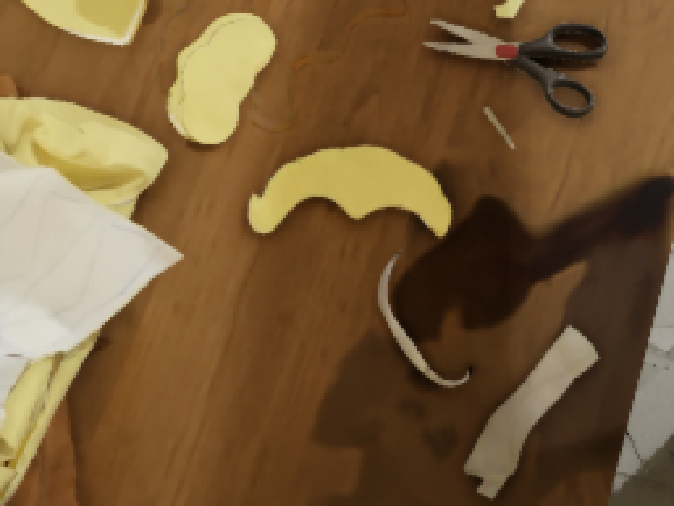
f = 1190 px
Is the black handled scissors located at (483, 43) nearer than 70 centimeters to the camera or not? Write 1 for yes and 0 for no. 0
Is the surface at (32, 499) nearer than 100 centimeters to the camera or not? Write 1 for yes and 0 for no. 1
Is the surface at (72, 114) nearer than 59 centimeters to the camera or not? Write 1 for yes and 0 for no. 0
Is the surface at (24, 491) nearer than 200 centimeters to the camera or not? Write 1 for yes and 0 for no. 1
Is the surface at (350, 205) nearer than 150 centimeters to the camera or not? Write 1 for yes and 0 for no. 1
